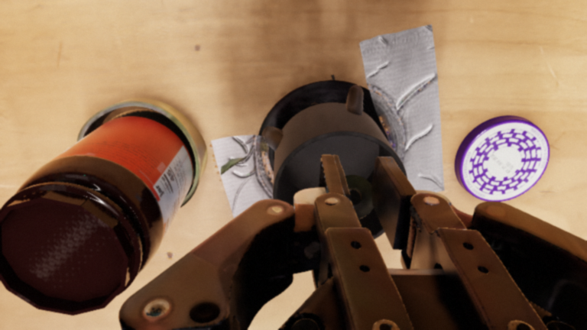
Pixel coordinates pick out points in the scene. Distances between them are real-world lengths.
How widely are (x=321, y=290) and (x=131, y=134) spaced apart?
0.17 metres

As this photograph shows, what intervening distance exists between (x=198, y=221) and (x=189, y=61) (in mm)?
125

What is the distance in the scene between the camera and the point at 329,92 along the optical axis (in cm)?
27.3

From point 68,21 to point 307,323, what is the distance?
0.26m

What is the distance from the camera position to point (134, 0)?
0.25m

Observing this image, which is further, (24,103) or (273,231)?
(24,103)

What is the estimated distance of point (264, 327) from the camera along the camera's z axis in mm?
362

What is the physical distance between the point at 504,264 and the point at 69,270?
0.591ft

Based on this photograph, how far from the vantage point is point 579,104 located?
11.21 inches

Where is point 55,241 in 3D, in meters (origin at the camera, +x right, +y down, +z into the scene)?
(-0.106, 0.034, 0.177)

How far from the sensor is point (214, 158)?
11.66 inches

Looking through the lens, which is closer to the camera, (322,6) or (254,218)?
(254,218)

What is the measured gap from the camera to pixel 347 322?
0.08 meters

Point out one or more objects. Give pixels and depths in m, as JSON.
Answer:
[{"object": "hollow ring", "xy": [199, 156], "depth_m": 0.271}]

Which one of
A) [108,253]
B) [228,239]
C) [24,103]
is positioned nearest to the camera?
[228,239]

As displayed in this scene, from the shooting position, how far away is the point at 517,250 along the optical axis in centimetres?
11.3

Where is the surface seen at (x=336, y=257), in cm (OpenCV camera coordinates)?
(1.0, 2.2, 9.3)

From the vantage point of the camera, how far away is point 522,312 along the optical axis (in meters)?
0.08
